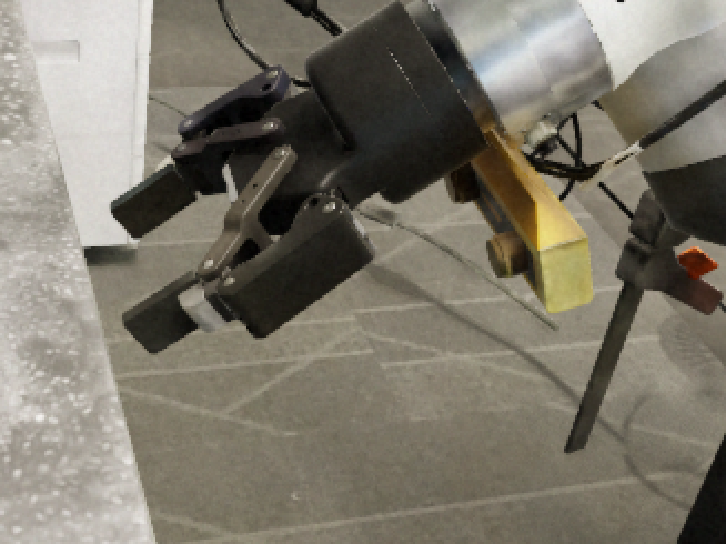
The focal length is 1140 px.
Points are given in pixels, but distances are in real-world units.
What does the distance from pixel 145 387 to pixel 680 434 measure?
2.499 ft

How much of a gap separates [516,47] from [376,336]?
1.306m

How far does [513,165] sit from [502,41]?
0.067m

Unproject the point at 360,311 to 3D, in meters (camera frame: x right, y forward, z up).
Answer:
(-0.004, 1.771, -0.062)

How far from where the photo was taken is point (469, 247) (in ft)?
6.471

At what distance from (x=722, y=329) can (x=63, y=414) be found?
5.806 ft

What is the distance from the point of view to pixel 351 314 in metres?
1.763

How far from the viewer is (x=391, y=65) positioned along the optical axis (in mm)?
446

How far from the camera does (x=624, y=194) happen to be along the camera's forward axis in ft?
7.326

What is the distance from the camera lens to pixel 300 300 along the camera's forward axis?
43.5 centimetres

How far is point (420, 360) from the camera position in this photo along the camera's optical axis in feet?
5.568

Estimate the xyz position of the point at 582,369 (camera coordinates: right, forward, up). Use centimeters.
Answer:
(33.0, 174.5, -14.7)

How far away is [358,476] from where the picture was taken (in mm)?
1481

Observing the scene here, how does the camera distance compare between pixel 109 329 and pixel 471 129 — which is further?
pixel 109 329

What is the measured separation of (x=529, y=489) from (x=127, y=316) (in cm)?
114.0

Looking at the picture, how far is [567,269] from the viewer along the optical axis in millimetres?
480

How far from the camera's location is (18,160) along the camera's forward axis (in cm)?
35.5

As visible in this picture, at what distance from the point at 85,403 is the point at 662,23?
28.4 centimetres

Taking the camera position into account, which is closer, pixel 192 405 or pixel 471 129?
pixel 471 129

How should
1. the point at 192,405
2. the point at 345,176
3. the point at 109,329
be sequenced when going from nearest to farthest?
1. the point at 345,176
2. the point at 192,405
3. the point at 109,329

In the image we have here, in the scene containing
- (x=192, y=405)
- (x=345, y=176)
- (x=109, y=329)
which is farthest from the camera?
(x=109, y=329)

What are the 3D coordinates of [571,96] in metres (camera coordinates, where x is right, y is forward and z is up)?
(0.082, 0.454, 0.069)

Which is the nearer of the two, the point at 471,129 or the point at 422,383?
the point at 471,129
